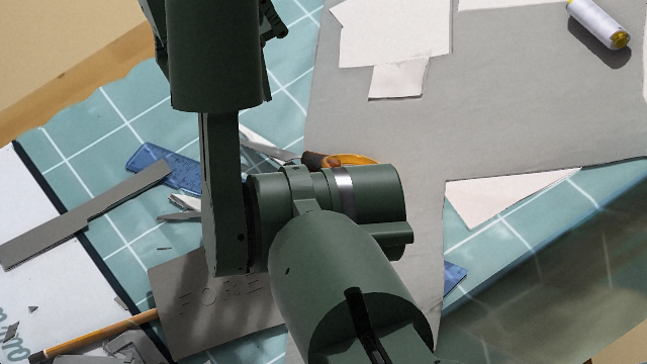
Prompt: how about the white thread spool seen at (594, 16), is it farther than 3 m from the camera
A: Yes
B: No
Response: B

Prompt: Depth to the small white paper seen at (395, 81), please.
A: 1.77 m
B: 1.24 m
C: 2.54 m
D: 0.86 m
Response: A

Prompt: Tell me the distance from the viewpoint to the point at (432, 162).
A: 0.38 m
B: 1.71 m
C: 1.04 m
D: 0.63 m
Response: B

